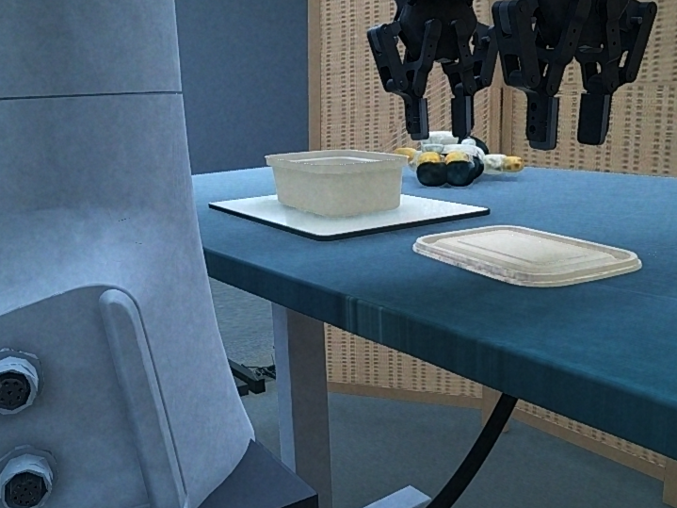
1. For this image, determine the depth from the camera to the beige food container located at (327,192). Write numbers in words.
seventy-seven centimetres
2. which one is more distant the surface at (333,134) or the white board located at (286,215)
the surface at (333,134)
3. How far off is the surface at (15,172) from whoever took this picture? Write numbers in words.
twenty-one centimetres
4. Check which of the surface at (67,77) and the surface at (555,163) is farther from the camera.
the surface at (555,163)
